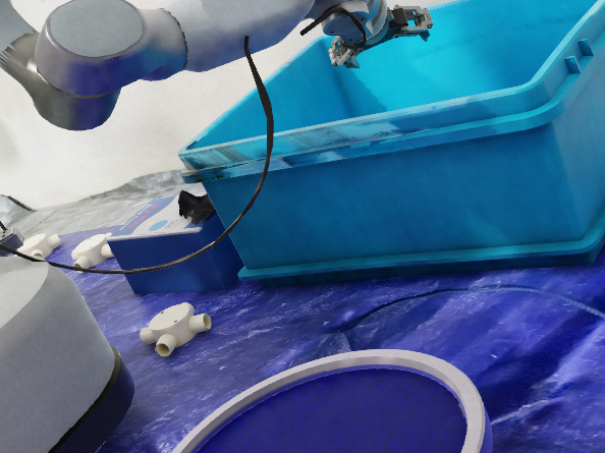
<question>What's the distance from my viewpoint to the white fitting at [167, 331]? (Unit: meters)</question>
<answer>Roughly 1.44 meters</answer>
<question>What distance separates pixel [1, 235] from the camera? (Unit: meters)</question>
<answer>Roughly 1.63 meters</answer>
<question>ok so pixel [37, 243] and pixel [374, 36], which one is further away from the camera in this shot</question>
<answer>Pixel [37, 243]</answer>
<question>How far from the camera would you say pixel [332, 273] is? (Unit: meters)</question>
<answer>Roughly 1.43 meters</answer>
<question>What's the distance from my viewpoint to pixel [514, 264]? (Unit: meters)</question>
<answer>Roughly 1.27 meters</answer>
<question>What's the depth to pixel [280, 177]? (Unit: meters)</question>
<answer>Roughly 1.37 meters</answer>
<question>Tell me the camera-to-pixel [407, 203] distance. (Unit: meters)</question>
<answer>Roughly 1.29 meters</answer>
